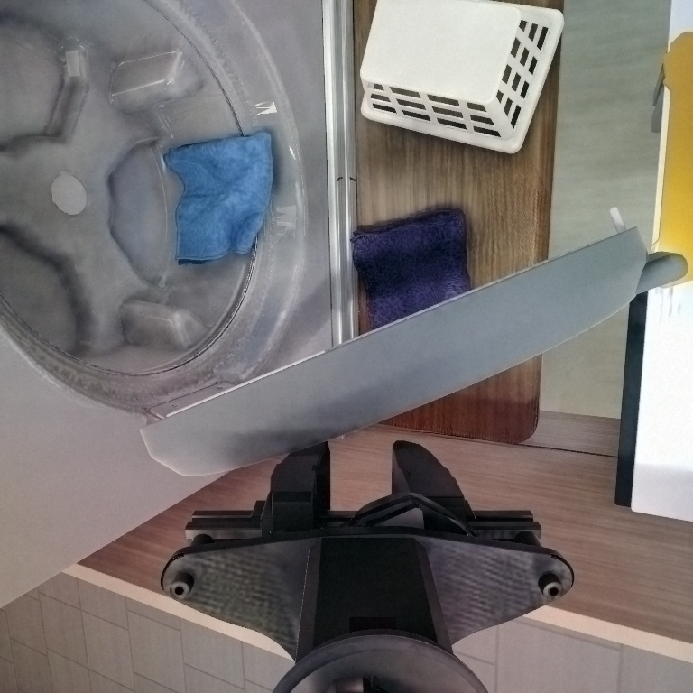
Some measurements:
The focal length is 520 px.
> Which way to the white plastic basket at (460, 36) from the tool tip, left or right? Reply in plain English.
It's right for the white plastic basket.
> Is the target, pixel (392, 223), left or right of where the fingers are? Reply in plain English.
Right, judging by the image.
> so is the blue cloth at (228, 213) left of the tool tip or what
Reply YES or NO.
YES
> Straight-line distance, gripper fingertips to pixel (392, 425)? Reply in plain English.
Looks like 32.7cm.
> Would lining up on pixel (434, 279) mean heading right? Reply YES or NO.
YES
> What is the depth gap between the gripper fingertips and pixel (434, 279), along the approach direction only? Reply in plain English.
Roughly 28.5cm ahead of the tips.
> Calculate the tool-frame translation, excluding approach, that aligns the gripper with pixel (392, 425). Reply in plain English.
Shift 4.0cm right and 9.7cm down.
